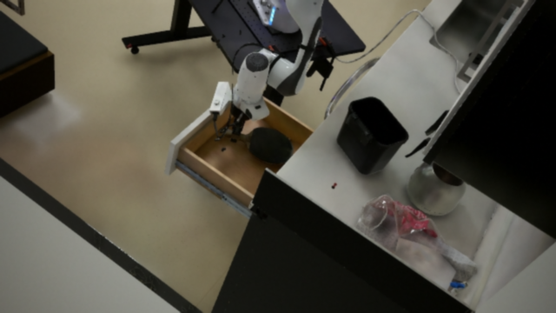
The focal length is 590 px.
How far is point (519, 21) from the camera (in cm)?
101.7
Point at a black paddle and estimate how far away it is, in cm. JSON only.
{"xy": [268, 146], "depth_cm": 201.6}
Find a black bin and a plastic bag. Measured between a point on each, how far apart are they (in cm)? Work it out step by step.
Black bin: at (376, 144), depth ~ 173.4 cm
Plastic bag: at (374, 209), depth ~ 161.1 cm
Gap in the image plane ~ 18.2 cm
Depth gap = 173.4 - 161.1 = 12.3 cm
Total distance = sqrt(gap in the image plane**2 + depth gap**2) = sqrt(18.2**2 + 12.3**2) = 22.0 cm
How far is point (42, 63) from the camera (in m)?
2.63
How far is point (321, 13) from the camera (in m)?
2.49
